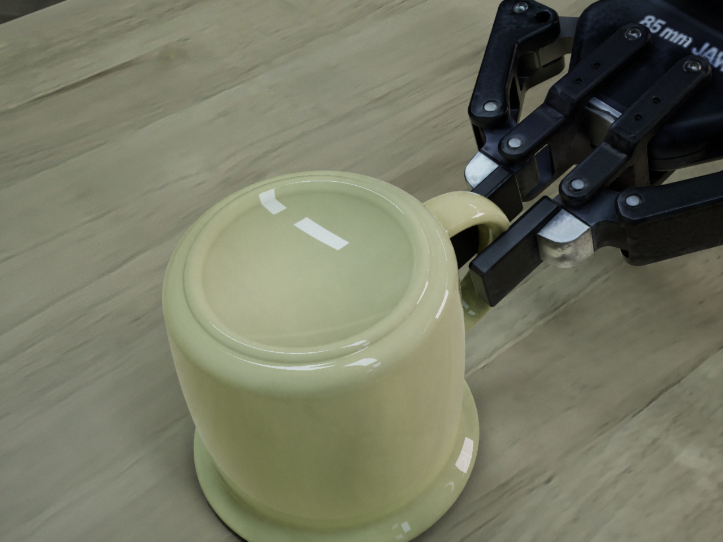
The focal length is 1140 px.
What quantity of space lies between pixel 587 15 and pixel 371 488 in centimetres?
19.1

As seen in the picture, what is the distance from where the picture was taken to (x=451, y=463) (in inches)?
14.30

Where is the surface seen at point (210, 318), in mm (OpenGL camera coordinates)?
(-41, -13, -308)

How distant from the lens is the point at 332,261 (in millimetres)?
322

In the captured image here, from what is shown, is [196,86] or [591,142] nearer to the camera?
[591,142]

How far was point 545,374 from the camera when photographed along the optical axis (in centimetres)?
41.5

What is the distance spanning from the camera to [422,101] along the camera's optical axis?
53.8cm

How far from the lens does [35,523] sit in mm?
364

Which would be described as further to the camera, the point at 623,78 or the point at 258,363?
the point at 623,78

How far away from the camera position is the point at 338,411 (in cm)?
30.2

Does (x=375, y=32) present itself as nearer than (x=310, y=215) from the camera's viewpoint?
No

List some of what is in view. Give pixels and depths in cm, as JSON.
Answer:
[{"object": "yellow cup", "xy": [325, 448], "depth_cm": 31.2}]

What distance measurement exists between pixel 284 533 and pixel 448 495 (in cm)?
5.3

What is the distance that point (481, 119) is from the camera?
39.4cm

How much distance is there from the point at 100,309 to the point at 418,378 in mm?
170

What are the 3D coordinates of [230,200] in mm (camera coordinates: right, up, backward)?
(-39, 21, -341)

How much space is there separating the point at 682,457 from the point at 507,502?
0.212 ft

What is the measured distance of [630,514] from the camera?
37.2 cm
